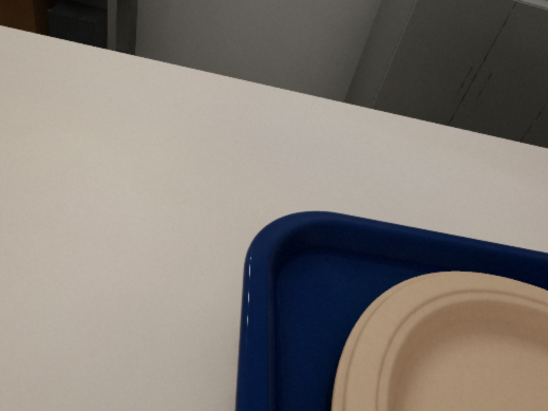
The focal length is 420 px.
Between pixel (x=501, y=406) and pixel (x=421, y=257), the nearer to the camera turns out to be pixel (x=501, y=406).
The range from the camera to pixel (x=344, y=365) is 17.5 centimetres.
Pixel (x=277, y=276) has a depth from the camera of 23.4 centimetres.
Pixel (x=403, y=317) is at a depth of 20.0 centimetres.
As the crow flies, pixel (x=344, y=365) to pixel (x=336, y=347) is 3.2 centimetres.
Judging by eye, pixel (x=339, y=317) is 22.2 centimetres from the camera.
